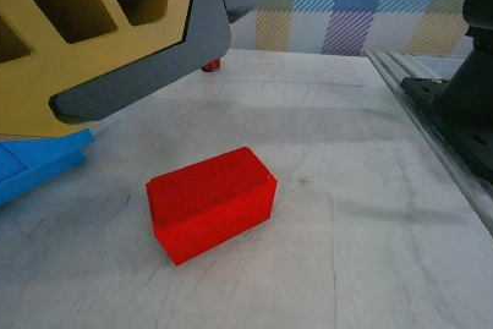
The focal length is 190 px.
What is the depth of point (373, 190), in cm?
14.1
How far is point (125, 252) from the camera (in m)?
0.11
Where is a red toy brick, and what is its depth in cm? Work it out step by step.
Position in the image: (192, 192)
Edge pixels: (151, 219), (264, 165)
Size in the image = sqrt((264 - 151)^2 + (219 - 165)^2) = 125 px
Actual size: about 6.1 cm
Distance = focal length * actual size / size in the image = 190 * 6.1 / 125 = 9.3 cm
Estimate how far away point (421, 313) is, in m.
0.09
